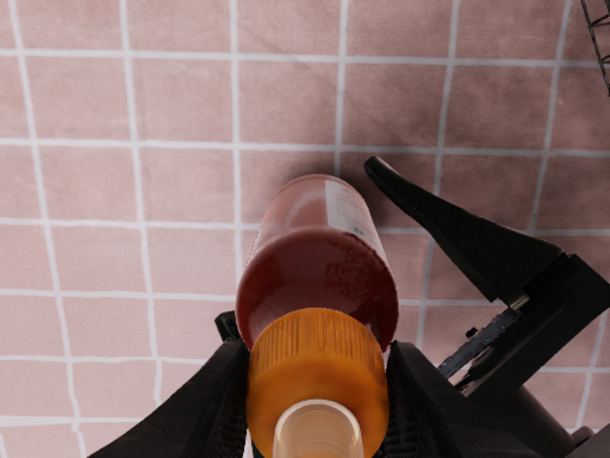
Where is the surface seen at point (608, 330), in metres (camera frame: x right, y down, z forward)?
(0.159, 0.054, 0.245)

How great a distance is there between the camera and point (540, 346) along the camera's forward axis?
145 millimetres

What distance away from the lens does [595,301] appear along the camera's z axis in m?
0.146

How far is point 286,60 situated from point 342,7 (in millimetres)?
32

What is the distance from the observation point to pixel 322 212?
154 millimetres

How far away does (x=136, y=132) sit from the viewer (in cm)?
21.6

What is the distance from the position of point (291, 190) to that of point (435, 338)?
0.385ft

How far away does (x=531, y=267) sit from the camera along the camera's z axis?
13.7 centimetres

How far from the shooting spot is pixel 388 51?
0.204 metres

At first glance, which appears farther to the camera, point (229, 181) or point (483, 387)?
point (229, 181)

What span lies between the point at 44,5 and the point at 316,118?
4.96 inches

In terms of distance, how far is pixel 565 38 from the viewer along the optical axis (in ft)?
0.665

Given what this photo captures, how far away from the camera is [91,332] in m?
0.250

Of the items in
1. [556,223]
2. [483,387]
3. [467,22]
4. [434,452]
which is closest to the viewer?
[434,452]

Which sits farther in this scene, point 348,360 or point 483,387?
point 483,387

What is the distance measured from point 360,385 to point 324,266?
0.041m

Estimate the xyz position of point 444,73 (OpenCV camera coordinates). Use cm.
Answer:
(6.2, -6.9, 20.6)
